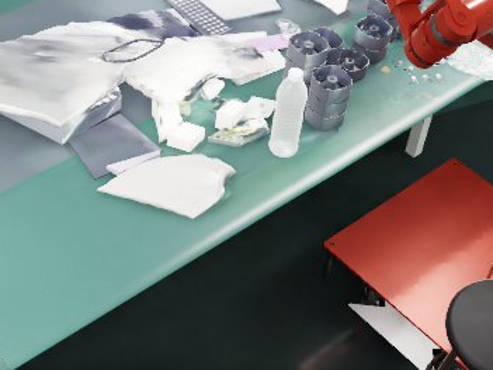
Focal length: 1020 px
the white box at column 179, row 139 z-depth (cm) ... 224
the plastic housing at column 313, row 51 width (real) (cm) ... 9
d(the plastic housing at column 313, row 51, the studded tray at column 188, row 3) (cm) ... 47
distance from camera to the studded tray at column 188, row 3 (cm) ... 267
